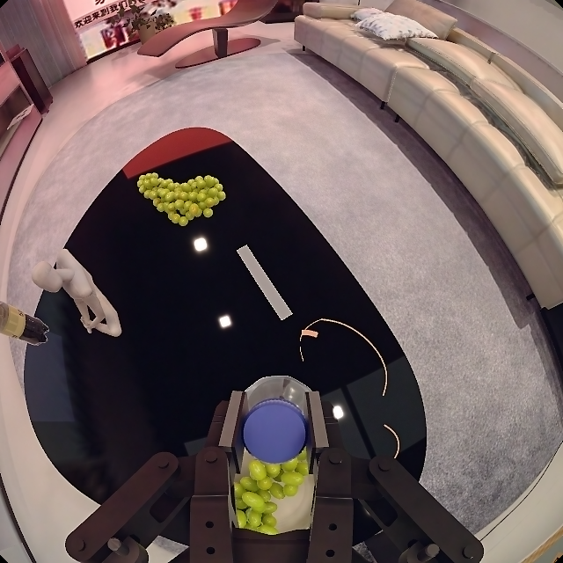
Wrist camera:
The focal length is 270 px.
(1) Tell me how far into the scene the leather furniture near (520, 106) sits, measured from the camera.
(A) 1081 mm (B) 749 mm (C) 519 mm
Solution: B
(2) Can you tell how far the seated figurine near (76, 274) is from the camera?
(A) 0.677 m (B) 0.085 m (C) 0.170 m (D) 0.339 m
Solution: D
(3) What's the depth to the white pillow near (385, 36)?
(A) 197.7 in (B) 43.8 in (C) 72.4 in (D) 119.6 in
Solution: B
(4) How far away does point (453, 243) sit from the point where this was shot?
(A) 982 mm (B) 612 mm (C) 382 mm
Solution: A
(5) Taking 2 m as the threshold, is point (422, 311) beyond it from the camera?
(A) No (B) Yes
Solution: A
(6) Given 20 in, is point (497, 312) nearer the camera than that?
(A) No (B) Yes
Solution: A
